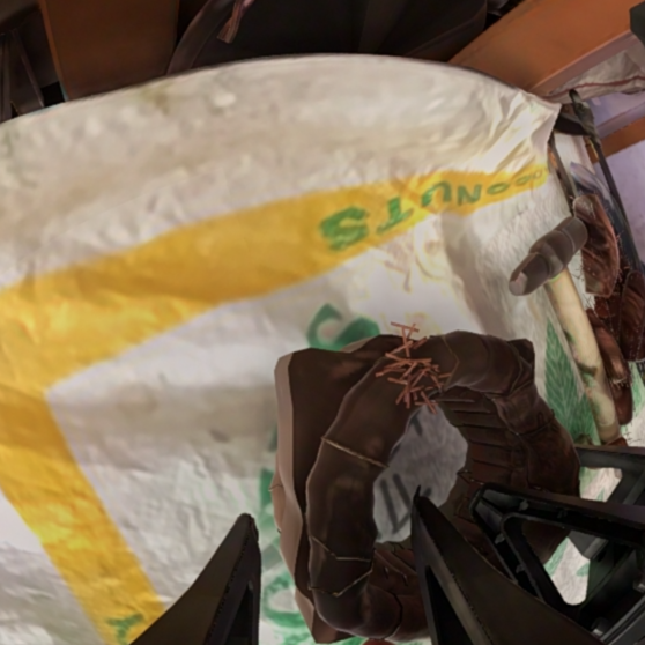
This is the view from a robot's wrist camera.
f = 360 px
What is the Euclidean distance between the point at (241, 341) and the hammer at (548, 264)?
Around 18.8 cm.

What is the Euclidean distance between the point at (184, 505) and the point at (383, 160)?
Around 16.9 cm.

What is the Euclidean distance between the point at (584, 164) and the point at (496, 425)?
Around 35.6 cm.

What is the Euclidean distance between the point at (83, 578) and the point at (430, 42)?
Around 32.9 cm.

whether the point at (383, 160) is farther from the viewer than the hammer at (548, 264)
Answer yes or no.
No.

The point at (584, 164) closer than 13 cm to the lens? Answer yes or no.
No.

